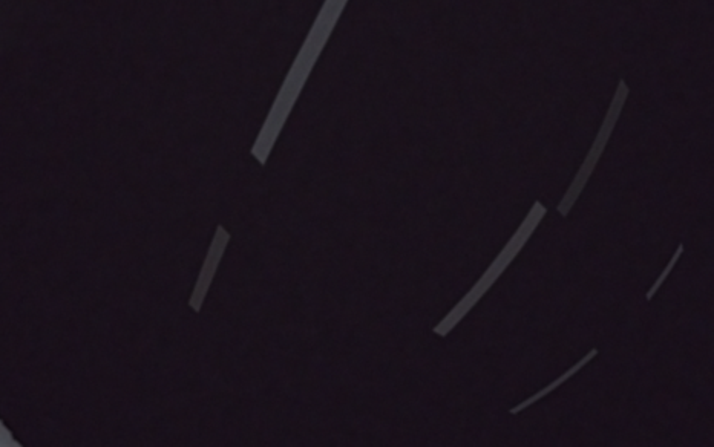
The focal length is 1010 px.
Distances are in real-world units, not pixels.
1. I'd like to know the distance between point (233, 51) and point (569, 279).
Best guess: 1.6cm.
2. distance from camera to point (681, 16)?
About 3.9cm.
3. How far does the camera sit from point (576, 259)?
Roughly 3.9cm from the viewpoint.
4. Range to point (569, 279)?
It's 3.9cm away.
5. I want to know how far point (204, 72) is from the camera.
Estimated at 3.8cm.
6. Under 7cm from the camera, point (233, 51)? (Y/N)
Y
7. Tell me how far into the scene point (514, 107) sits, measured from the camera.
About 3.8cm.
